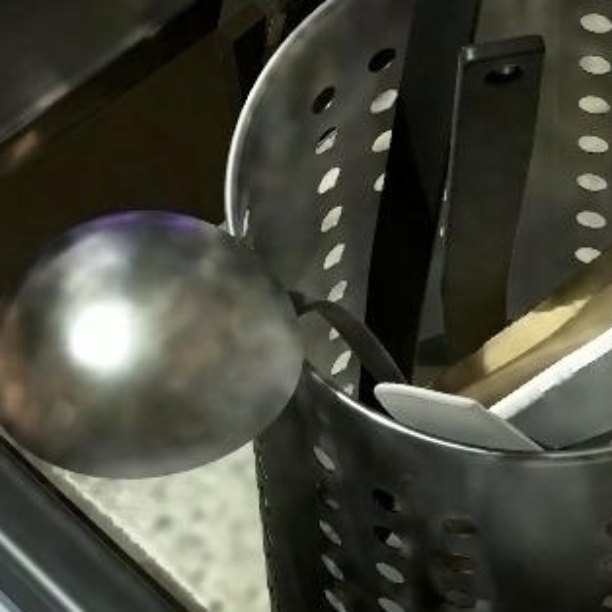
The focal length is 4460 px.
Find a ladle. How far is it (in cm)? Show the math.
Pixel: (112, 355)
Opposite edges: (127, 212), (223, 457)
Apparent span = √((223 - 127)² + (457 - 212)²) = 263 px
Physical span ≈ 4.9 cm
Depth = focal length × physical span / apparent span = 4460 × 4.9 / 263 = 83.1 cm
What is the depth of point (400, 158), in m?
0.880
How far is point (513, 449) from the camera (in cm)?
81.8
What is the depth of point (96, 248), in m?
0.789
